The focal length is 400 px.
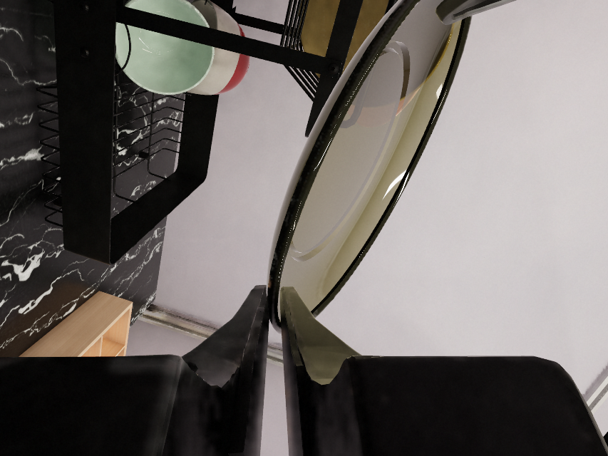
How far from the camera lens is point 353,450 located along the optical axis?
34 millimetres

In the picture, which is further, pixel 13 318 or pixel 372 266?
pixel 372 266

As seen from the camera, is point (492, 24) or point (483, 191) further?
point (483, 191)

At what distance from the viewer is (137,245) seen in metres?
0.691

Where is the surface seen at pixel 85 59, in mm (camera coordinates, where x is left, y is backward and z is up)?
(174, -318, 134)

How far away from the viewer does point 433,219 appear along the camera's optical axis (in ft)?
2.424

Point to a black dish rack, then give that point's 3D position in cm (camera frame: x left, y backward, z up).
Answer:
[91, 48], at (16.6, -31.3, 14.0)

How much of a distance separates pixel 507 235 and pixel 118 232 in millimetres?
639

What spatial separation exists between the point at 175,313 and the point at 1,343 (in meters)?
0.468

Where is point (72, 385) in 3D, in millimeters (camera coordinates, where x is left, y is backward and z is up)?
(19, -33, -13)

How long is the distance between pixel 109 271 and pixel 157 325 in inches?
11.82

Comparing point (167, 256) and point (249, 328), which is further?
point (167, 256)

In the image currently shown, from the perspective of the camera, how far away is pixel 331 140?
0.100 metres

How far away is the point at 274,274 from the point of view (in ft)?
0.384

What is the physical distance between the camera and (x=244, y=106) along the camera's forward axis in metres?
0.708

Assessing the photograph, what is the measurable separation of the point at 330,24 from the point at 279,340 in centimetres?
68.4

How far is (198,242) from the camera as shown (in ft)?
2.730

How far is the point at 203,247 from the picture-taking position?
2.740 feet

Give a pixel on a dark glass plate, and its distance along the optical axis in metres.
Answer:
[401, 75], 0.178 metres
